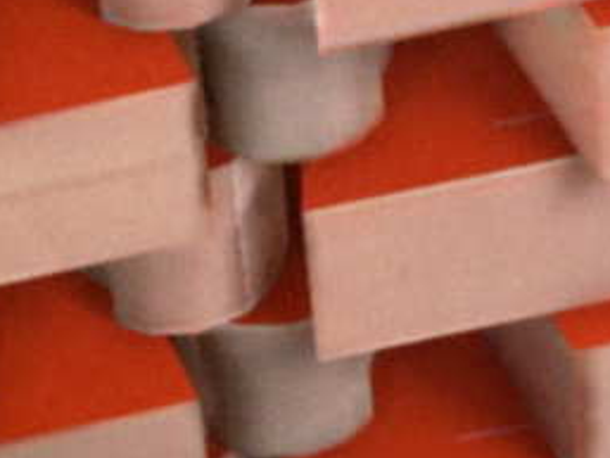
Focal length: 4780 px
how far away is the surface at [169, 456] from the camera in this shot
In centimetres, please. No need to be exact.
It's roughly 91 cm from the lens.
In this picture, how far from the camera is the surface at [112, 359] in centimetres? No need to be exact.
Maybe 91 cm.
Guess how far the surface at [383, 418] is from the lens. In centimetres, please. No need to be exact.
I'd estimate 95 cm.
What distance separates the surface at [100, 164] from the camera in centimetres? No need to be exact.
I'd say 85 cm.
